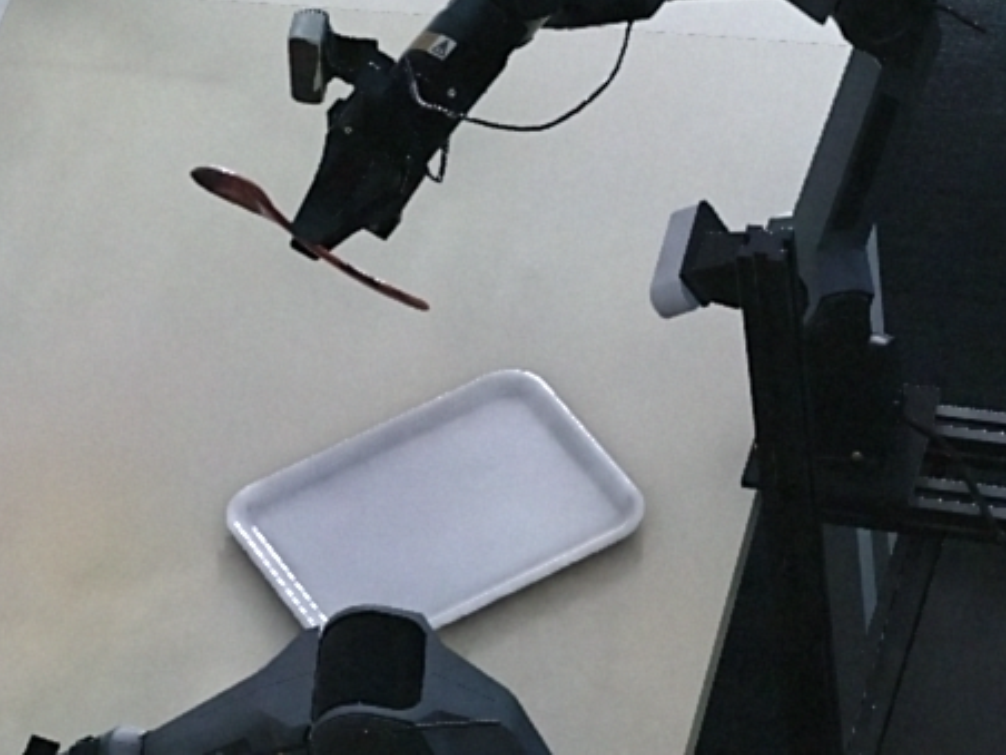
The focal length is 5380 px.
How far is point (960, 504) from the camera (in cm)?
376.8
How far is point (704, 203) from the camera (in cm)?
335.8
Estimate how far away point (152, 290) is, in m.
4.083
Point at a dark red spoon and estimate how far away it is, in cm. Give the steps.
Position in the image: (257, 197)
Edge pixels: (193, 167), (280, 212)
Apparent size = √((280 - 193)² + (212 - 167)²) = 98 px
True size ≈ 6.4 cm
Depth = focal length × true size / apparent size = 5380 × 6.4 / 98 = 351.3 cm
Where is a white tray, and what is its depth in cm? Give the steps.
Position in the image: (477, 486)
Edge pixels: (276, 588), (594, 439)
Apparent size = √((594 - 276)² + (588 - 439)²) = 351 px
True size ≈ 25.9 cm
Depth = focal length × true size / apparent size = 5380 × 25.9 / 351 = 397.0 cm
